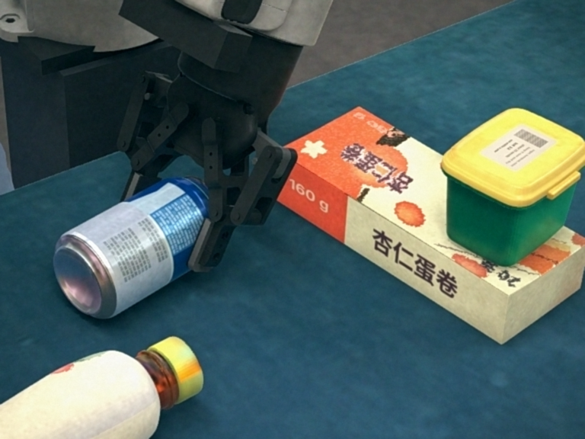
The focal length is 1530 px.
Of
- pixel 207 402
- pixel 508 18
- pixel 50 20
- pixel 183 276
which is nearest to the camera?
pixel 207 402

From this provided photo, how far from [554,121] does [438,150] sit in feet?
0.360

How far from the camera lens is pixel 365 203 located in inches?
42.32

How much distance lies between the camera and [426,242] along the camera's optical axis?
104.2 cm

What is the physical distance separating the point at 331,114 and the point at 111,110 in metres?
0.207

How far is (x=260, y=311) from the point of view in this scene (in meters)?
1.045

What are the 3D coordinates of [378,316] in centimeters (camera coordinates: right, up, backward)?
(5.9, -6.6, -104.5)

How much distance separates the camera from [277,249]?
1.101 metres

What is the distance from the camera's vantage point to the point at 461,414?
970mm

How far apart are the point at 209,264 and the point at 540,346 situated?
0.230 m

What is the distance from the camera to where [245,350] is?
1013mm

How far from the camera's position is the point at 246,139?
3.324 feet

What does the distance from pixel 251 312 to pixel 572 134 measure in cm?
24.8

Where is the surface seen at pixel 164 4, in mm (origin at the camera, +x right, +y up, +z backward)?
(-81, 137, -970)

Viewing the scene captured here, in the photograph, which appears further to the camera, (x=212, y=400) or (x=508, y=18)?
(x=508, y=18)

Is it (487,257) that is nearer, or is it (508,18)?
(487,257)

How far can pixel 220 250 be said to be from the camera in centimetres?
103.8
